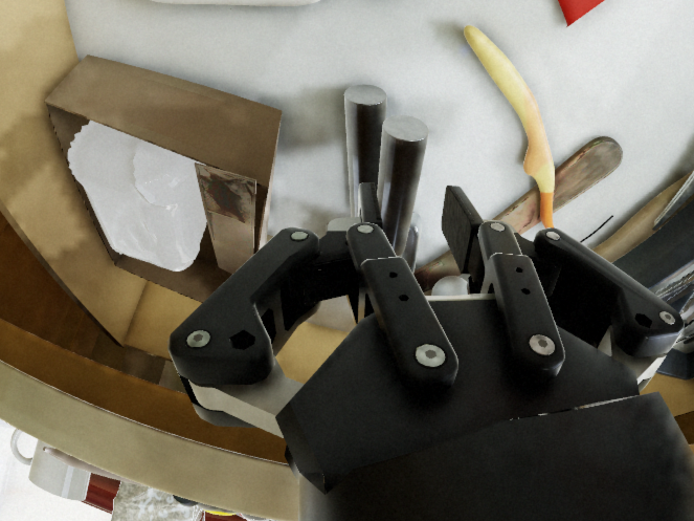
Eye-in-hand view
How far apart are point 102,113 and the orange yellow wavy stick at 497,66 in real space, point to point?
202 mm.
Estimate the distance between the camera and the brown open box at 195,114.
186 mm.
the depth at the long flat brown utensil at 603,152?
183 mm.
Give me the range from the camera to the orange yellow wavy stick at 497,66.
154 mm.
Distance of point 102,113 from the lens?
171 mm.
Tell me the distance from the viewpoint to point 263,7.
155 mm.
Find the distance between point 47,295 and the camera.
366 mm.
